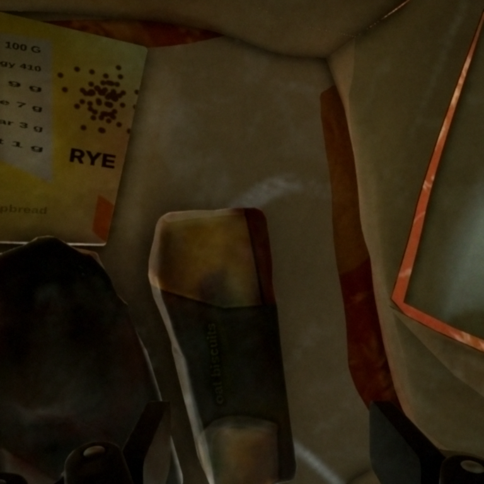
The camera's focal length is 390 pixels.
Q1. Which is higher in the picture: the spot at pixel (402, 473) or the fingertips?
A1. the fingertips

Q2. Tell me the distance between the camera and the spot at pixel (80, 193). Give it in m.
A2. 0.214 metres

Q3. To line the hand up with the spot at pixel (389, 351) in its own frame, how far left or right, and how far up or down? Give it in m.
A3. right by 0.092 metres / down by 0.015 metres

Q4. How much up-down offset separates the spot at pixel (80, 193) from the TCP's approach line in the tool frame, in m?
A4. up by 0.087 metres

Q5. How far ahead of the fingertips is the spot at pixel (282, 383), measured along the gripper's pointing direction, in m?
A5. 0.069 metres

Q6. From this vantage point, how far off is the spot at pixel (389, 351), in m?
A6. 0.270 metres

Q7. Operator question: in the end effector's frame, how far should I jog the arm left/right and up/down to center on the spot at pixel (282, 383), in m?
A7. right by 0.012 metres / down by 0.012 metres

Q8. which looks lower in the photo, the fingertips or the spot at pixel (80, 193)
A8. the fingertips

